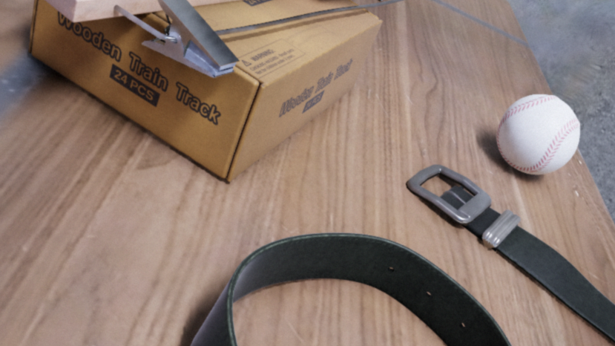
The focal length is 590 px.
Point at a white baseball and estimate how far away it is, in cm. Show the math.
Pixel: (533, 125)
Edges: (509, 163), (567, 105)
Size in the image = √((567 - 509)² + (163 - 105)²) = 82 px
Real size ≈ 6.9 cm
Distance from the camera = focal length · real size / size in the image = 590 · 6.9 / 82 = 49.6 cm
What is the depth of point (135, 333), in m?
0.251
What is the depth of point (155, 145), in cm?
34.6
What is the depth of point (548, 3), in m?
1.075
